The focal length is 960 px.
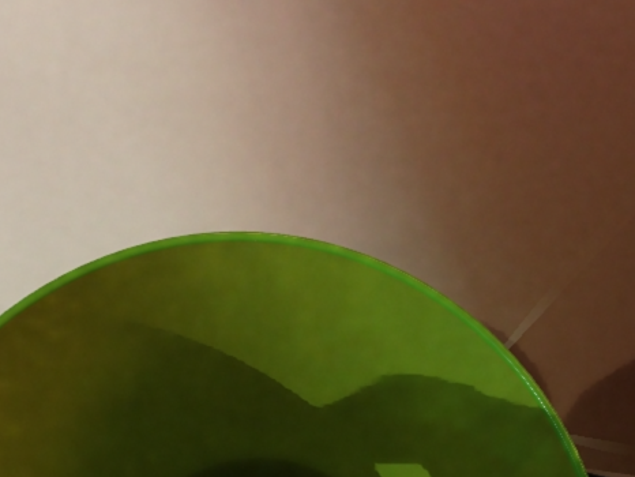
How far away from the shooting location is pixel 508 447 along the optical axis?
11.1 cm

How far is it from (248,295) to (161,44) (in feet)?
0.80

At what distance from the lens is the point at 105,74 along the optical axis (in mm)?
339

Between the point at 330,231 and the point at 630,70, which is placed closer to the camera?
the point at 330,231

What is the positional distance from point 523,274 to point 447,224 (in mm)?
30

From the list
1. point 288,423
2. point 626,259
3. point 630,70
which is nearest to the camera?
point 288,423

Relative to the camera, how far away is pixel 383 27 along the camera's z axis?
348mm

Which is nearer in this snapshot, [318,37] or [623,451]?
[623,451]

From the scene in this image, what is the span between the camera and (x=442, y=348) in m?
0.11

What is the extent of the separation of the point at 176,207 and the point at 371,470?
0.18m

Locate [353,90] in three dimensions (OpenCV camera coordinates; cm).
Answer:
(1.3, -5.2, 33.8)

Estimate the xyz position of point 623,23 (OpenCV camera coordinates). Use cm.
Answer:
(11.1, -7.8, 35.0)

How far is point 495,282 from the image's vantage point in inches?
12.17

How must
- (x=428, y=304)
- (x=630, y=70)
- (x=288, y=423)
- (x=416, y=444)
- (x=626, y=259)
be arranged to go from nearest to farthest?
(x=428, y=304) → (x=416, y=444) → (x=288, y=423) → (x=626, y=259) → (x=630, y=70)

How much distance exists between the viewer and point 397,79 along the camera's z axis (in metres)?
0.34

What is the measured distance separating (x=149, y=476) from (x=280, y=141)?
0.18 meters

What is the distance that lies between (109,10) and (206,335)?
25.1 centimetres

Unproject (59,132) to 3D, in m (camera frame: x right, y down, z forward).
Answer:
(-0.089, -0.036, 0.329)

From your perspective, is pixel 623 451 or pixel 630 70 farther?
pixel 630 70

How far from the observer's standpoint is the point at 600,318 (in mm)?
305

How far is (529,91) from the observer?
338 mm

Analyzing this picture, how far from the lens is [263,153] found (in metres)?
0.33

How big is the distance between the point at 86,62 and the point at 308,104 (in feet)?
0.27
